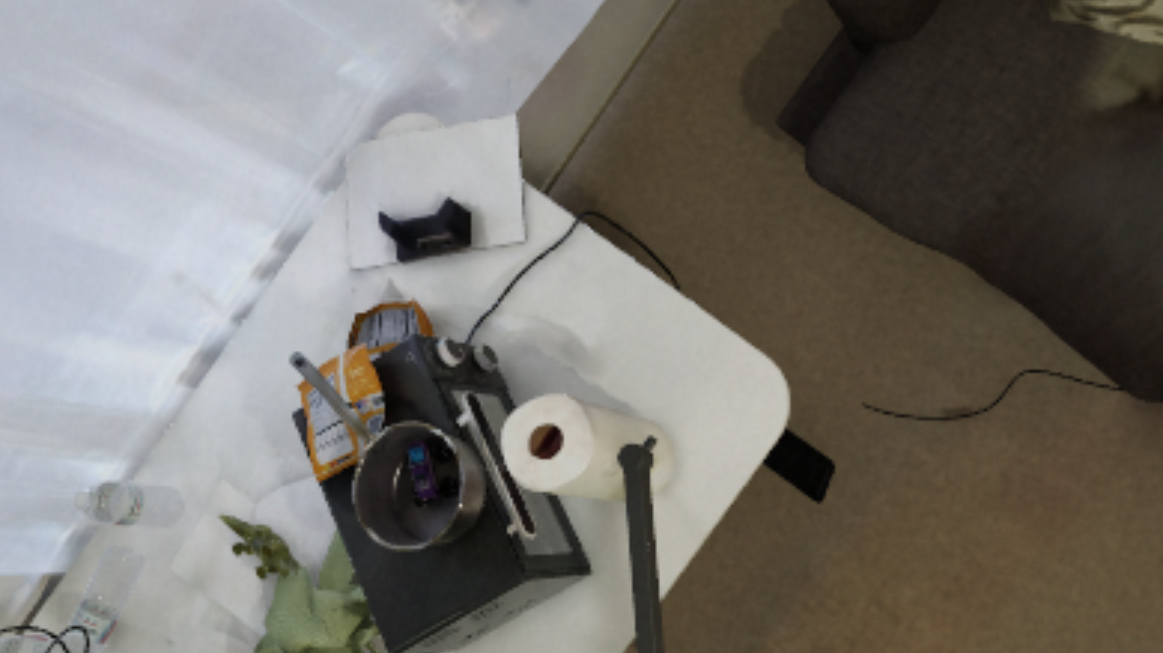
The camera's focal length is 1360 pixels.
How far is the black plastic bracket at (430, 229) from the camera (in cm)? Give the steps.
True size ≈ 12.3 cm
Edge pixels: (393, 238), (471, 221)
Apparent size = sqrt((471 - 393)^2 + (238 - 221)^2) = 80 px
Depth = focal length * true size / apparent size = 1360 * 12.3 / 80 = 209.1 cm
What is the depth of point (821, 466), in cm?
246.2
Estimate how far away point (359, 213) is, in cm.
207.2
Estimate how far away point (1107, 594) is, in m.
2.274
